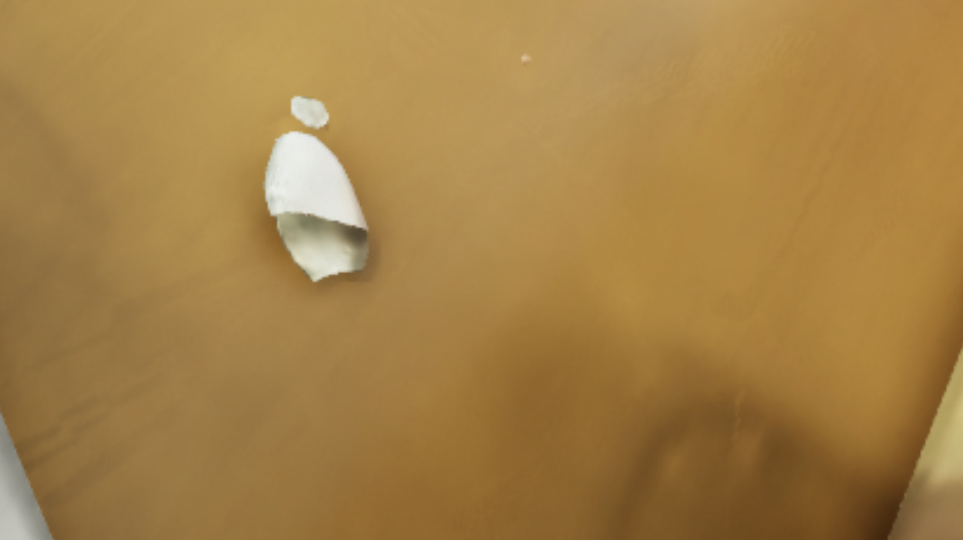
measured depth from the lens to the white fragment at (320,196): 21 cm
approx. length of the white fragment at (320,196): 2 cm
